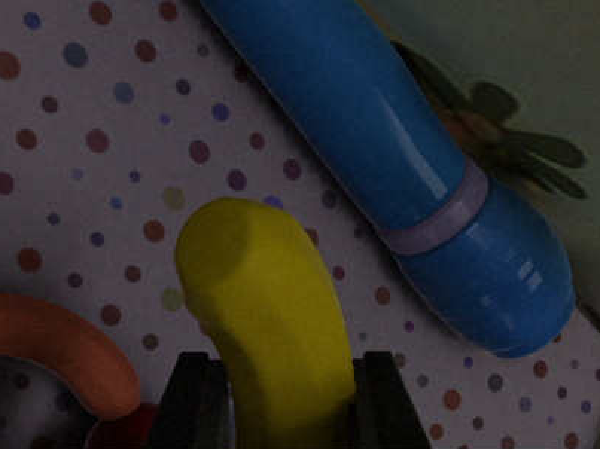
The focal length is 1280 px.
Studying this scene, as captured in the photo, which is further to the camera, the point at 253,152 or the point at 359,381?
the point at 253,152

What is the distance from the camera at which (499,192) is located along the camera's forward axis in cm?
44.6

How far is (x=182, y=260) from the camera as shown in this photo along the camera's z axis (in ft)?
0.543

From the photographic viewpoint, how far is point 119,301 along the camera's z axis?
407mm

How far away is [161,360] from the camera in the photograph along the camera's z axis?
0.417m

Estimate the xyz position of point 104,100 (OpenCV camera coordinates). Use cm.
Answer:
(-6.1, -3.9, 40.1)

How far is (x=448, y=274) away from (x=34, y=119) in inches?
5.93

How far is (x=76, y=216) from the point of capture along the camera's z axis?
0.397 metres

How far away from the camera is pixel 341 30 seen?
0.405 meters

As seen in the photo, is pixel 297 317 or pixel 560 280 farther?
pixel 560 280

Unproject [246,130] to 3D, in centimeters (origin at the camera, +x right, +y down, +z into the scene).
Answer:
(-1.8, -3.2, 43.2)

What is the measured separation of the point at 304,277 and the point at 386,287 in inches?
12.03

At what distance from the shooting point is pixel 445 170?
432mm

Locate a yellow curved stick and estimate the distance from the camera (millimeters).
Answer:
(267, 289), 163 millimeters

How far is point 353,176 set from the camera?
42.8 cm

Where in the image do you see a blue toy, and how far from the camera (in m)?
[486,271], 0.442 m

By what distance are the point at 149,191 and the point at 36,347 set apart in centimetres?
7.1

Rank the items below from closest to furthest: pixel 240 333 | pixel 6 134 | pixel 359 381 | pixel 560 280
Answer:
pixel 240 333
pixel 359 381
pixel 6 134
pixel 560 280

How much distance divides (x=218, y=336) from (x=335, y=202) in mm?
285
